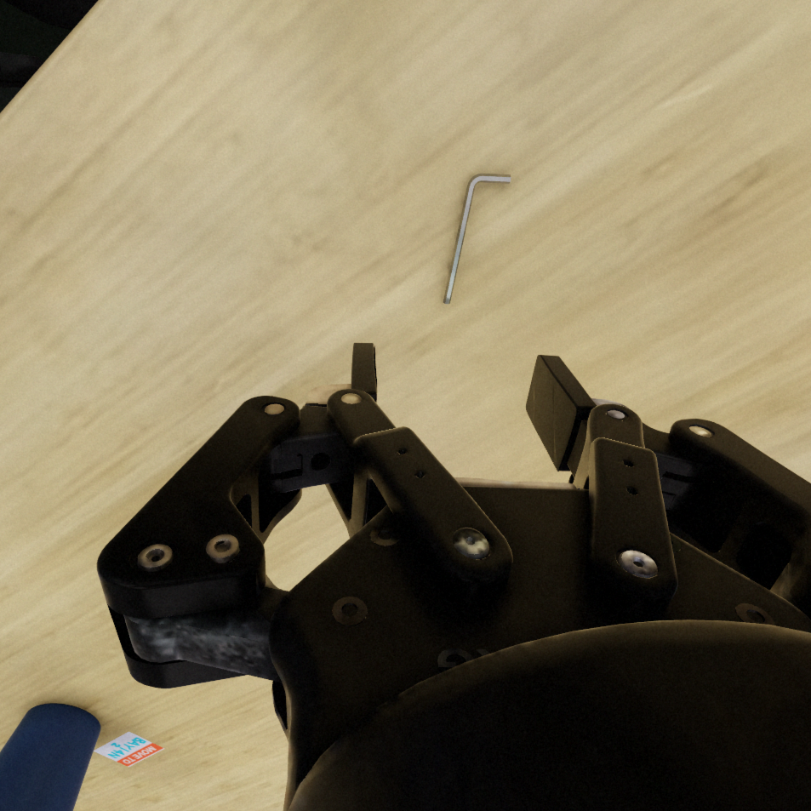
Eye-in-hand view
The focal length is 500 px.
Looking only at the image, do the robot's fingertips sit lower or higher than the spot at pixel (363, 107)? Lower
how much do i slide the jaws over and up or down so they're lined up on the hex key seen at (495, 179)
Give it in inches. 0.9 inches to the right; 2.1 inches up
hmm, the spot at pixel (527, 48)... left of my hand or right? Right
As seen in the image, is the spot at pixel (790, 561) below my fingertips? Yes
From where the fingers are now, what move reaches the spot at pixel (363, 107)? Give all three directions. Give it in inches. 1.2 inches to the left; 3.1 inches up; 2.9 inches forward
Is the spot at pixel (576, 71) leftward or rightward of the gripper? Right
